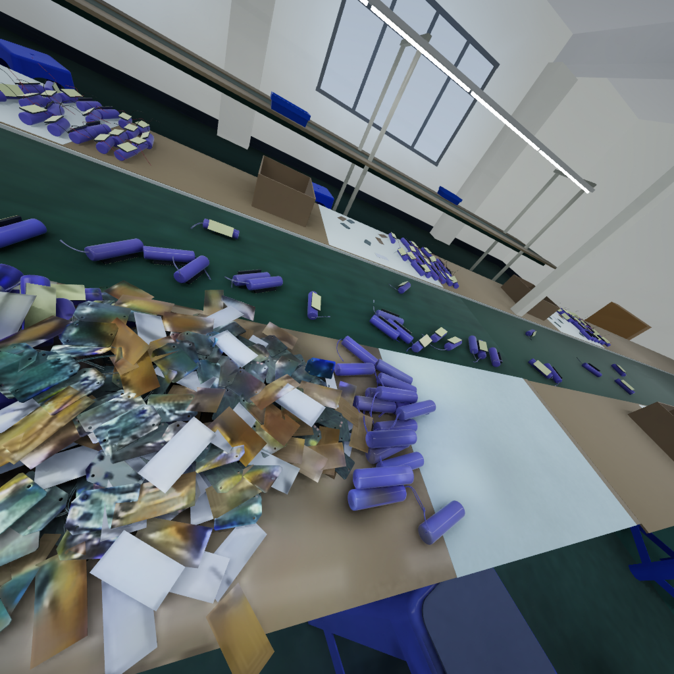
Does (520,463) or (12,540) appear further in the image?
(520,463)

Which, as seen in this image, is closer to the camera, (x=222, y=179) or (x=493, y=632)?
(x=493, y=632)

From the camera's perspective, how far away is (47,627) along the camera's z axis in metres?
0.143

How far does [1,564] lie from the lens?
14.4 centimetres

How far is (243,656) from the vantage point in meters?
0.167

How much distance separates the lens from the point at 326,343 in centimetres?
41.7

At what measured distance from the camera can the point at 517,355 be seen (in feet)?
2.503

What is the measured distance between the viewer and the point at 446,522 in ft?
0.896

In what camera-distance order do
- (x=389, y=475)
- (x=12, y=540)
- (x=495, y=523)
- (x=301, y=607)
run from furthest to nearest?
(x=495, y=523) > (x=389, y=475) > (x=301, y=607) > (x=12, y=540)

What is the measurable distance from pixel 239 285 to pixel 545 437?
0.661 metres

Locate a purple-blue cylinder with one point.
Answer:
[365,497]

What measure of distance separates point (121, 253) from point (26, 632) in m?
0.375

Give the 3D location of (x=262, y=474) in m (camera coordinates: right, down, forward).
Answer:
(-0.066, 0.123, 0.225)

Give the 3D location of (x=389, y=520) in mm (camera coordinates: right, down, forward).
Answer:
(56, 195, 268)

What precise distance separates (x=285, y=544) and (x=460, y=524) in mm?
213

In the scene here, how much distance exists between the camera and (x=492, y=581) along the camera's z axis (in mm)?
580

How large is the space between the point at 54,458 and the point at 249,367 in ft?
0.504

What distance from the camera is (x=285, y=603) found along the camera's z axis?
0.193 m
